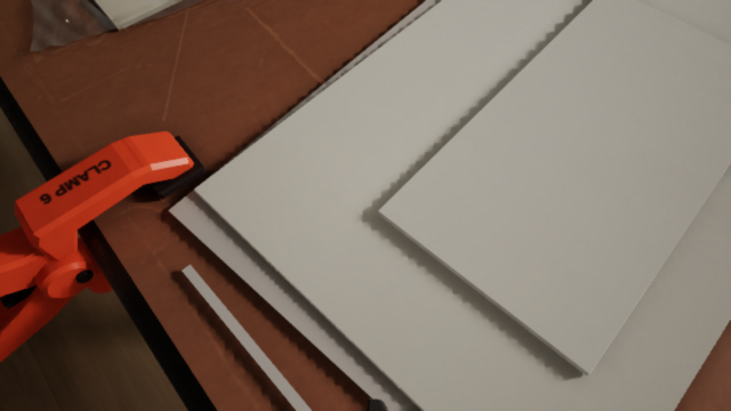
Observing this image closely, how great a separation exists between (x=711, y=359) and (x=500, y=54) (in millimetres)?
170

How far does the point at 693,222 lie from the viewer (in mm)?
222

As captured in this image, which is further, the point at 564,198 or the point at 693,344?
the point at 564,198

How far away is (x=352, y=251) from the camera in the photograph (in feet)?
0.710

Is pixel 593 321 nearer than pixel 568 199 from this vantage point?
Yes

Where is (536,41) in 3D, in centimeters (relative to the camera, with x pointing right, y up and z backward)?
(9.2, 8.8, -27.8)

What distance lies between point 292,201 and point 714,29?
24.8 centimetres

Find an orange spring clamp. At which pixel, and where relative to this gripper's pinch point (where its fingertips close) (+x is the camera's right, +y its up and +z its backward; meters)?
[29,295], offset (-0.154, 0.005, -0.130)

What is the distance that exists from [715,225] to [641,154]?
0.042m

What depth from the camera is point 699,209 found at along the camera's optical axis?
0.225m

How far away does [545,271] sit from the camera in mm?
207

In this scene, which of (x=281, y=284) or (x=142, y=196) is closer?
(x=281, y=284)

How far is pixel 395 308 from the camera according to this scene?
8.03 inches

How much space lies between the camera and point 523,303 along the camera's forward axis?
0.657 ft

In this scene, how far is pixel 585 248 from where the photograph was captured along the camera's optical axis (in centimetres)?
21.2

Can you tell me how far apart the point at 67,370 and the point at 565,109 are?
95.0cm

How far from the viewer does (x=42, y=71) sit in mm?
278

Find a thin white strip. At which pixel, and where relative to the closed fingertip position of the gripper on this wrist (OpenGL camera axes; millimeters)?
[272,372], offset (-37, -17, -90)

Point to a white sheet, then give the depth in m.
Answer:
(211, 223), 0.227 m

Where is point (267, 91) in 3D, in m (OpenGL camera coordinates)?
(-0.051, 0.059, -0.269)
